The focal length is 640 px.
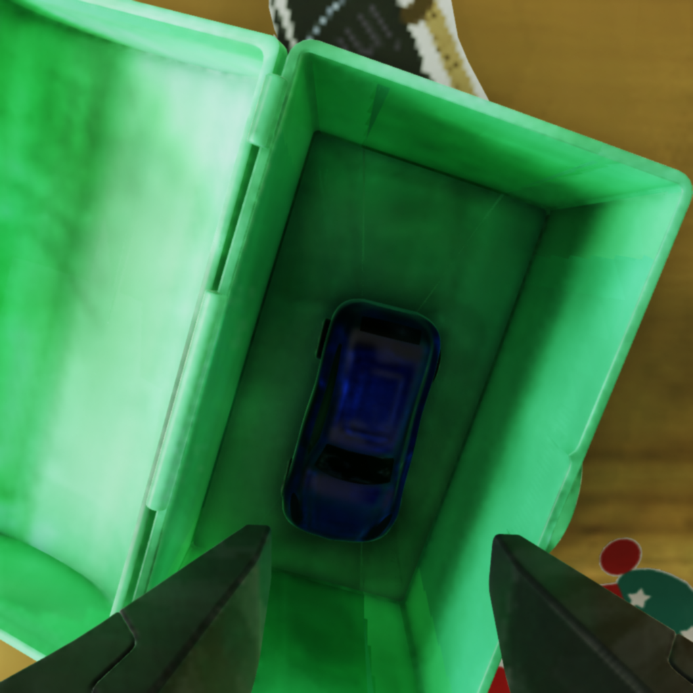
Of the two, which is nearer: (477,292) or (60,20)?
(60,20)

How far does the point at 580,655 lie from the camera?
71 mm

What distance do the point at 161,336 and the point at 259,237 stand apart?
0.037m

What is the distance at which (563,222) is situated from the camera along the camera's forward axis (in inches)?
6.42

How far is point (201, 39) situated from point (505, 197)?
0.294ft

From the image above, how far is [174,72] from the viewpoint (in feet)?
0.475

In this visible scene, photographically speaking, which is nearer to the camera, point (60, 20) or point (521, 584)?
point (521, 584)

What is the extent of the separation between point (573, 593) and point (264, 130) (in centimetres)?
8.6

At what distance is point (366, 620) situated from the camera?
0.182 metres

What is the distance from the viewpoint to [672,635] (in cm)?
7.0

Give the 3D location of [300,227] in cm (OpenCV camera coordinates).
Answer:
(-1.2, -3.2, 17.1)

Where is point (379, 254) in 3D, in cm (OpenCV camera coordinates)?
(0.9, -2.5, 17.3)

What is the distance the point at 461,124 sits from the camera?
12.4 centimetres

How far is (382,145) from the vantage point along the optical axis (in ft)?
0.527

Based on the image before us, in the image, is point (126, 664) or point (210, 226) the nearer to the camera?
point (126, 664)

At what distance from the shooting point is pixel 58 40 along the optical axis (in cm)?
14.7

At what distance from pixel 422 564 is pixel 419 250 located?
0.092 metres

